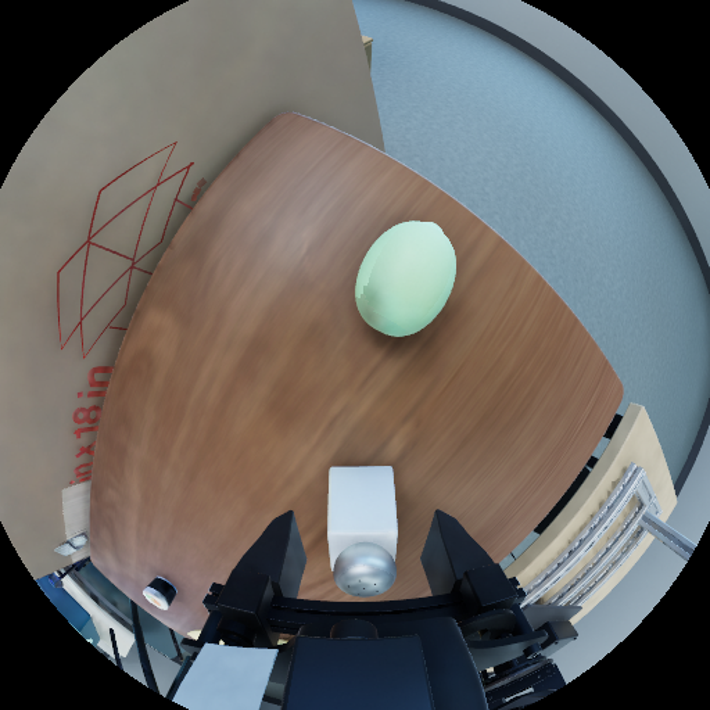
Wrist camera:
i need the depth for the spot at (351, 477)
Looking through the camera, the spot at (351, 477) is about 0.135 m away.
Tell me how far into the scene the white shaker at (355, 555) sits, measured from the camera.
The camera is separated from the white shaker at (355, 555) by 0.082 m.
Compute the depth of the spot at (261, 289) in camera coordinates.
The depth of the spot at (261, 289) is 0.141 m.
